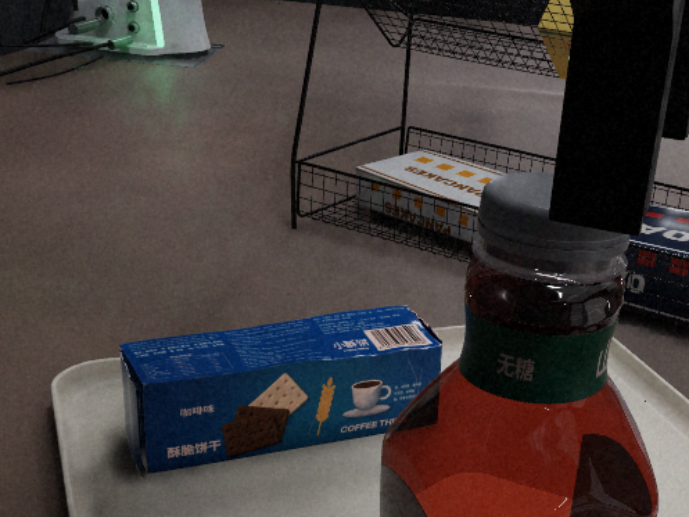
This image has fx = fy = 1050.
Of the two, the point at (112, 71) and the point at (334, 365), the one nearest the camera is the point at (334, 365).
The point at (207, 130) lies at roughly 1.3 metres from the camera.
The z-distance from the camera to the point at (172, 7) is 1.6 metres.
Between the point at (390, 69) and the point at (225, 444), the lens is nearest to the point at (225, 444).
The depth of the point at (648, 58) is 0.2 metres.
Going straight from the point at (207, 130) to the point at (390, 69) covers 0.5 metres.
